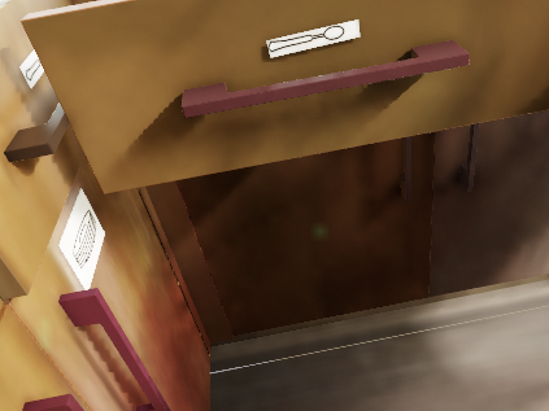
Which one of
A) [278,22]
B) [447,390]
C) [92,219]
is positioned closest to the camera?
[278,22]

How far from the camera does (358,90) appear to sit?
15.69 inches

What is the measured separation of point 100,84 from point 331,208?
1.653 ft

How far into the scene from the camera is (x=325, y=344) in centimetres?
106.7

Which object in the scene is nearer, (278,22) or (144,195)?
(278,22)

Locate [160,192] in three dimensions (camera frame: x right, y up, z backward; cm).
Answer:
(-18.1, 2.0, -76.1)

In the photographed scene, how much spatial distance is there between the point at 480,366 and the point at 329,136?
76.2 centimetres

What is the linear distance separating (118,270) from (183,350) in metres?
0.265

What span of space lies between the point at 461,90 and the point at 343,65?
0.108 meters

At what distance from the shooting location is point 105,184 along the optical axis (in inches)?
16.86

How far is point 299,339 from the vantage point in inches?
42.94

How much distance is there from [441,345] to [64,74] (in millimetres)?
920

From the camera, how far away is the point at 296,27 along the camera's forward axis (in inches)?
14.36

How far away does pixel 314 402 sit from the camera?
95.9 cm

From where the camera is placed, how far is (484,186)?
0.818m

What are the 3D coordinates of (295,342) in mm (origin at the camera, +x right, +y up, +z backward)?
(48, -315, -1084)

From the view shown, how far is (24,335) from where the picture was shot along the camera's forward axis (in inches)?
13.89

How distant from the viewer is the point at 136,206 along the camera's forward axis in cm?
69.3

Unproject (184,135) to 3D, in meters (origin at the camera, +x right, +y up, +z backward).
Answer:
(-0.076, 0.059, -0.408)

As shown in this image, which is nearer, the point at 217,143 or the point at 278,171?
the point at 217,143

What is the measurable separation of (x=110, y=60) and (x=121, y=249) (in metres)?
0.288

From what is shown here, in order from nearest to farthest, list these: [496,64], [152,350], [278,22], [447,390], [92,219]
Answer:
1. [278,22]
2. [496,64]
3. [92,219]
4. [152,350]
5. [447,390]
